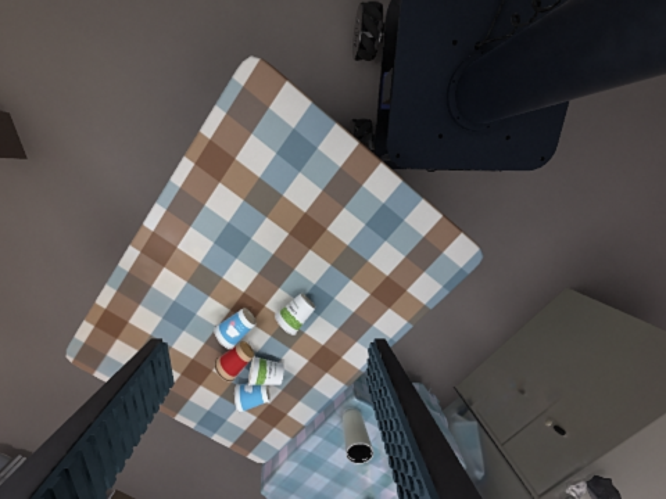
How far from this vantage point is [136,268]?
1.935ft

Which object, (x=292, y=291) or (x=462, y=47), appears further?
(x=462, y=47)

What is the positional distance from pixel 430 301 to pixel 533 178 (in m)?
0.78

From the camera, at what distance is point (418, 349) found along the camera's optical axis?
129.0cm

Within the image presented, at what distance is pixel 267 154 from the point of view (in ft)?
1.83

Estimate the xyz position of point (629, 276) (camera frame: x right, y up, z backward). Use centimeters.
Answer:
(125.9, -11.6, -129.9)

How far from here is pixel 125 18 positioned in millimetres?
788

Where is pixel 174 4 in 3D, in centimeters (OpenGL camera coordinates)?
(-52.3, 79.8, -79.9)

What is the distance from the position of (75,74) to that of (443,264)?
4.358 feet

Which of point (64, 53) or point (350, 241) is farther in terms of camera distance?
point (64, 53)

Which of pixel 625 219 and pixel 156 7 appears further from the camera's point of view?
pixel 625 219

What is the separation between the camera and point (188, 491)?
1395mm

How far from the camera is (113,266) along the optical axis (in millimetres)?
1002

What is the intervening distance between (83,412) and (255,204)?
1.796 ft

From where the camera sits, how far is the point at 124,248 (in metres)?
0.99

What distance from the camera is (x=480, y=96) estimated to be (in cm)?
64.5

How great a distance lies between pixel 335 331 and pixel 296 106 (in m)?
0.55
